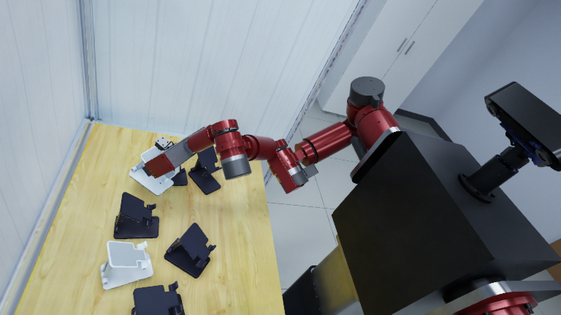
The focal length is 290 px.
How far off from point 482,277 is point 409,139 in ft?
0.88

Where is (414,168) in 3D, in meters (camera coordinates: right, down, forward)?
(0.262, 0.021, 0.561)

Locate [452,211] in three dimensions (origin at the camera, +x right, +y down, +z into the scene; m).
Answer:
(0.285, 0.090, 0.476)

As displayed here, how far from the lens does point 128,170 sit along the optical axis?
36.34 inches

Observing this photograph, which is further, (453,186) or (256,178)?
(256,178)

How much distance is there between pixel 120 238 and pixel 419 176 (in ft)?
2.44

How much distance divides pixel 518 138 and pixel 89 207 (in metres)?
0.98

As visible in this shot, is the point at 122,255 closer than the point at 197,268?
Yes

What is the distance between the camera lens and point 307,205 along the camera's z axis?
216.6 cm

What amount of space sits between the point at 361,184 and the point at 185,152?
0.43m

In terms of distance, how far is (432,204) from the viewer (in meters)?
0.51

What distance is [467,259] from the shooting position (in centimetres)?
44.2

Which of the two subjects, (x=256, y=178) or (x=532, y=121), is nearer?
(x=532, y=121)

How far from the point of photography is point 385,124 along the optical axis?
74.5 cm

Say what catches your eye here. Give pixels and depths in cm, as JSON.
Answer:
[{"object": "white phone stand", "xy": [120, 259], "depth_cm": 63.6}, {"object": "black phone stand", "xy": [191, 250], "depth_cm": 71.7}]

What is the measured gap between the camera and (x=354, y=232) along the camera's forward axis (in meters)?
0.69

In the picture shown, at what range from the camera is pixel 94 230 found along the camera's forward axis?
75.7cm

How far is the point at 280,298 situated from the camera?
0.82 metres
